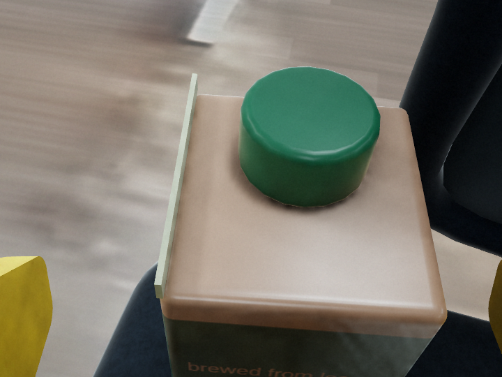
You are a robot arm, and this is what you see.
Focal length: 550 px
You're looking through the wrist camera. How would you move to aim straight at the spot at 139,329?
a) 4.2cm right, 7.9cm up
b) 4.2cm left, 7.9cm up
c) 4.2cm right, 7.9cm down
d) 4.2cm left, 7.9cm down
-> d
Is the gripper going to be short of the spot at 484,373 even after moving 4cm in the direction it points?
a) No
b) Yes
-> b
Quick sanity check: is the spot at 449,325 closer than 20cm to the end effector tips?
a) Yes
b) No
-> a
What planar move lines the claw up with the spot at 484,373, no forward motion?
a) 8.2cm right, 8.5cm down
b) 8.2cm left, 8.5cm up
c) 8.2cm left, 8.5cm down
d) 8.2cm right, 8.5cm up
-> a
